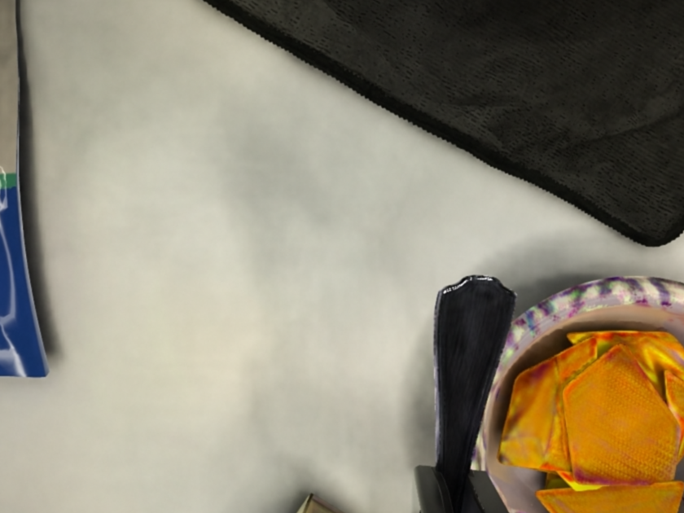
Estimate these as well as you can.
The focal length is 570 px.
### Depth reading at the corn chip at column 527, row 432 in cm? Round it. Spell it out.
Twenty-five centimetres

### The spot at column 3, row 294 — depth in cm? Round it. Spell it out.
Twenty-five centimetres

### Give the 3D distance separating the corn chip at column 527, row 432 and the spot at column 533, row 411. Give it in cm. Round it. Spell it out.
One centimetre

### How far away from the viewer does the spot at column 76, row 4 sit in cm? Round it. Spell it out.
Twenty-six centimetres

